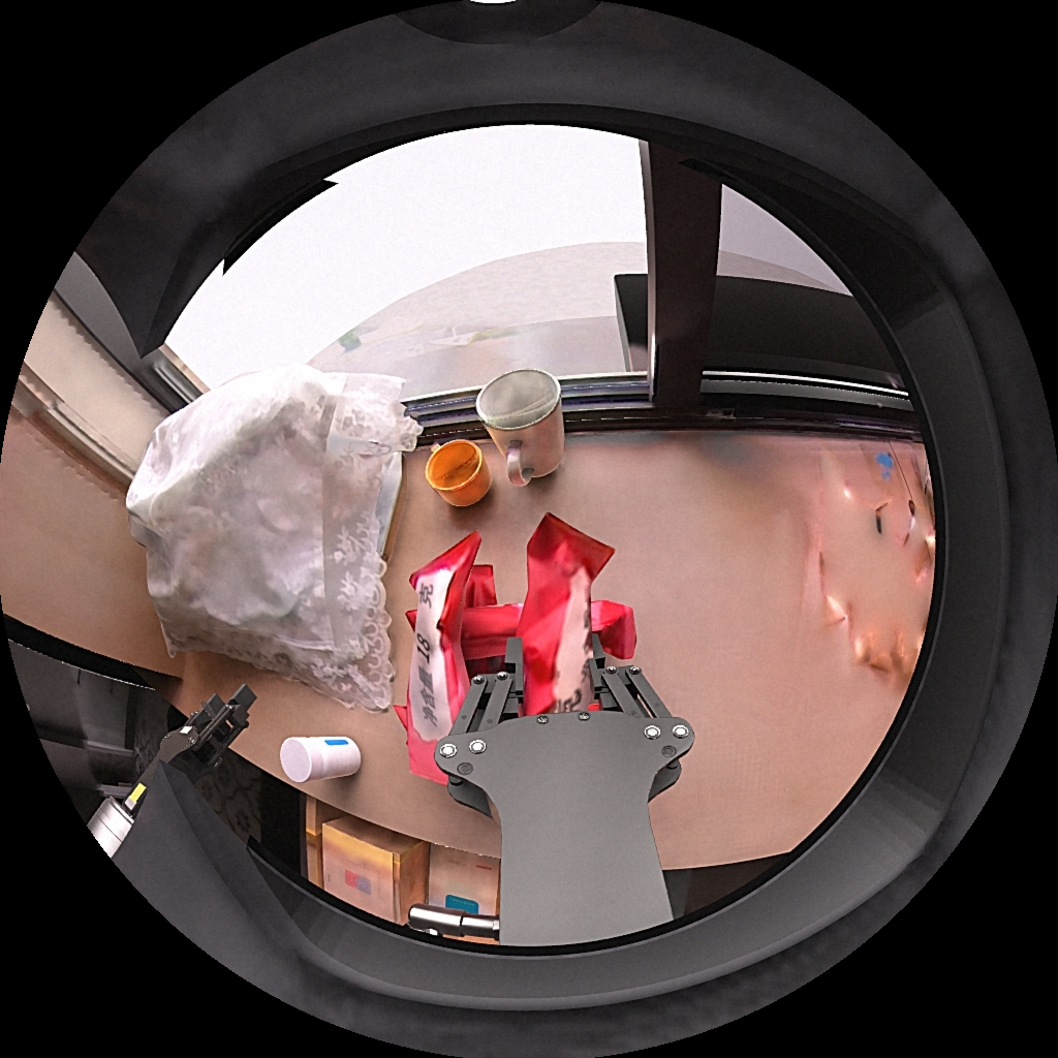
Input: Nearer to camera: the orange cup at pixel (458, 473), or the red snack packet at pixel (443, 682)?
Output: The red snack packet is closer to the camera.
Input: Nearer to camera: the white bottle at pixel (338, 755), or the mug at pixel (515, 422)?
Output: The white bottle is closer to the camera.
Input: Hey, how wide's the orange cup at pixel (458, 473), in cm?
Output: I'd estimate 7.5 centimetres.
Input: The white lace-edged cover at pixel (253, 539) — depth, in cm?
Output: It's roughly 31.8 centimetres from the lens.
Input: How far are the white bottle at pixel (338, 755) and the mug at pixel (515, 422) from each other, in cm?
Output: Roughly 41.8 centimetres.
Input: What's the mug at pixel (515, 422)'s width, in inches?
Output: Best guess: 3.0 inches.
